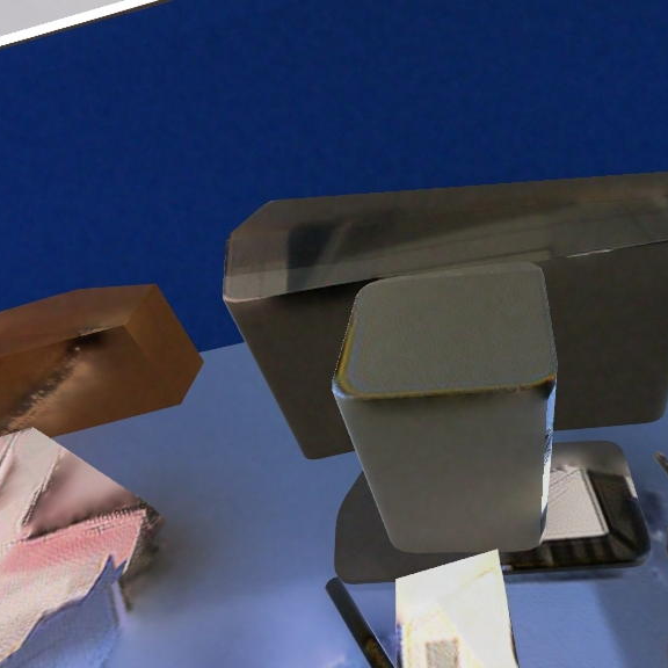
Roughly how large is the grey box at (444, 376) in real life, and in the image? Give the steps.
Real span ≈ 22.7 cm
Endpoints: (443, 270), (447, 551)
Span in pixels = √((447 − 443)² + (551 − 270)²) = 281 px
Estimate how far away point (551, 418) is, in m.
0.287
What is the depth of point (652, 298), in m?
0.361
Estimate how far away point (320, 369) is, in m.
0.425
